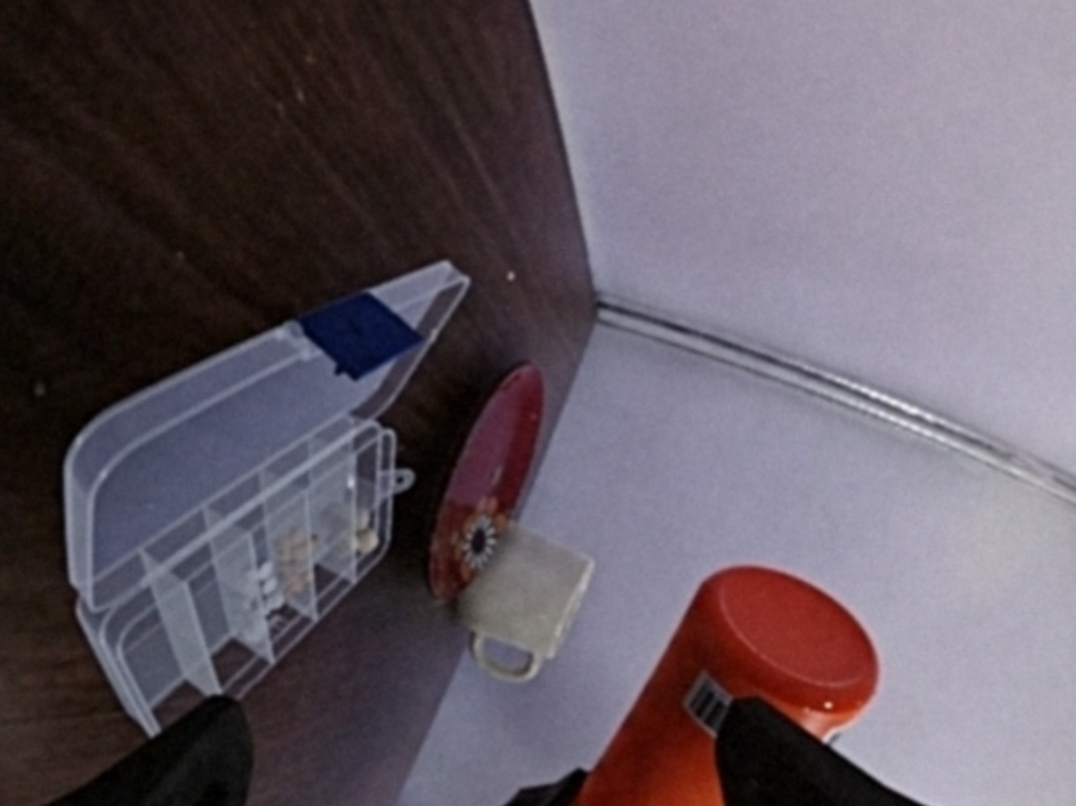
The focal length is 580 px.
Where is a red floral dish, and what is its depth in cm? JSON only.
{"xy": [494, 431], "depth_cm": 36.4}
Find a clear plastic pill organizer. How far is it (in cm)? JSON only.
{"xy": [170, 603], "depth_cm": 14.3}
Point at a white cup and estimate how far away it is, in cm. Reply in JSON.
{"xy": [534, 577], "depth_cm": 42.9}
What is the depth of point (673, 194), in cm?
39.8
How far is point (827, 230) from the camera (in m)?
0.346
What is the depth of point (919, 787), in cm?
43.1
